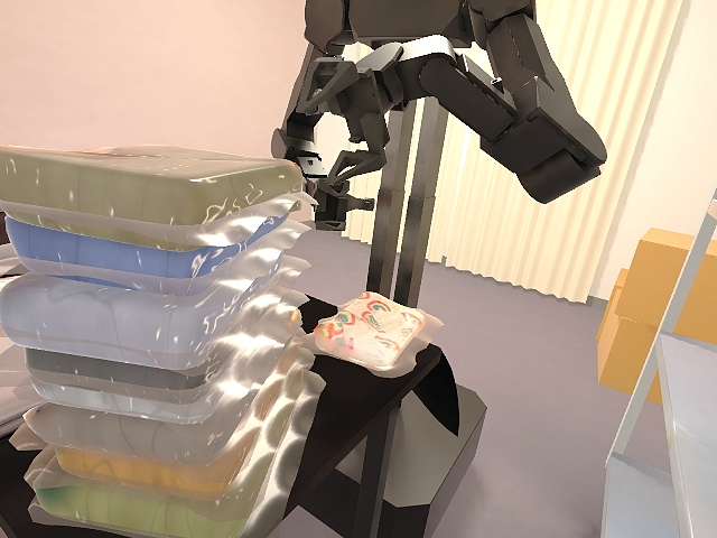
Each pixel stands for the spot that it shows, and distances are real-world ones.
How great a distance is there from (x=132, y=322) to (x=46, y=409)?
146 mm

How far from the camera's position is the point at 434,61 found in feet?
1.71

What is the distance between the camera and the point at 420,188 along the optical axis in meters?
1.05

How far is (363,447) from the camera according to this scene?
115.4cm

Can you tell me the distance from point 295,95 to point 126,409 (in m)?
0.97

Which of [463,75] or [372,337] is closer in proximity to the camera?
[463,75]

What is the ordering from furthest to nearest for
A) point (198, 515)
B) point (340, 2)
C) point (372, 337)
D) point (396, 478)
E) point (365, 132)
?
point (396, 478), point (340, 2), point (372, 337), point (365, 132), point (198, 515)

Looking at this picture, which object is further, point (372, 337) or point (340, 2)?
point (340, 2)

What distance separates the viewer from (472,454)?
1386 millimetres

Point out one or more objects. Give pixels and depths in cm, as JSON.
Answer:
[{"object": "bagged gray garment", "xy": [118, 437], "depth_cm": 33.0}, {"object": "bagged patterned garment", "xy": [360, 337], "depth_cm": 70.6}, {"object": "bagged olive garment", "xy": [136, 205], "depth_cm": 25.5}]

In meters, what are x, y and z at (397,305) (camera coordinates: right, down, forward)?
(0.081, 0.077, 0.859)

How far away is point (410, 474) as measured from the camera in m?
1.08

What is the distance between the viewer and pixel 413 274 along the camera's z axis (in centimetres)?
113.1

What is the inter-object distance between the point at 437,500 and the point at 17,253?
1088mm

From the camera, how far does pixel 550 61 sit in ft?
2.32

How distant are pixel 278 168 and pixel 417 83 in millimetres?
267

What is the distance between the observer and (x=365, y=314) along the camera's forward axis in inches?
30.89

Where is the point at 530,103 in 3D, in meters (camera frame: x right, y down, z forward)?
(0.239, -0.229, 0.566)
